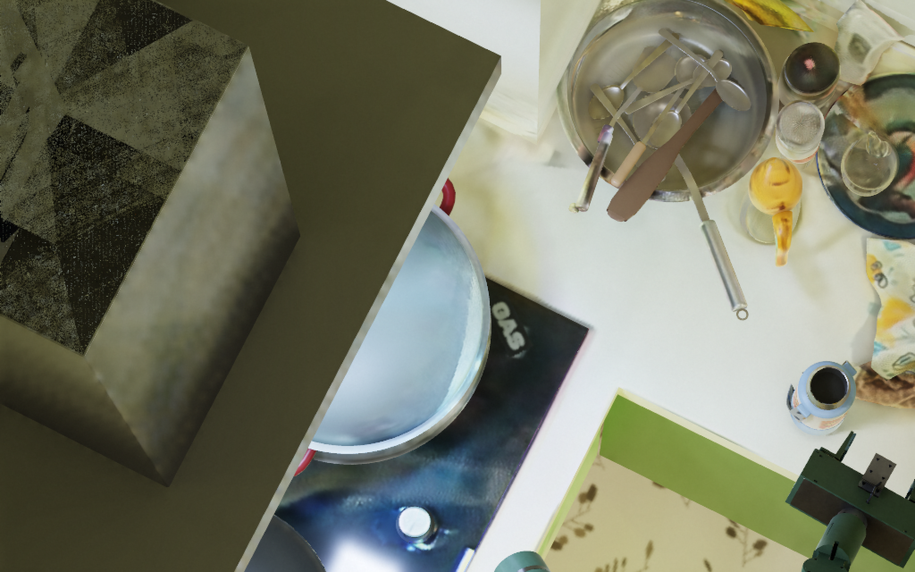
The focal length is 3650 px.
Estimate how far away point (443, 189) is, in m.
4.384
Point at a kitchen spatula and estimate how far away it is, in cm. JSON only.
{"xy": [653, 83], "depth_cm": 461.2}
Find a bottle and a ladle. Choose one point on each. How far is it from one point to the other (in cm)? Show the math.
Bottle: at (804, 122), depth: about 446.8 cm
Ladle: at (711, 226), depth: about 445.4 cm
Gap in the image plane: about 17.1 cm
Depth gap = 446.8 - 445.4 = 1.4 cm
Total distance = sqrt(gap in the image plane^2 + depth gap^2) = sqrt(17.1^2 + 1.4^2) = 17.2 cm
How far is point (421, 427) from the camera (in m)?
4.303
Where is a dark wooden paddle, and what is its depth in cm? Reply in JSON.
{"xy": [643, 176], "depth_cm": 448.9}
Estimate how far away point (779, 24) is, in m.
4.539
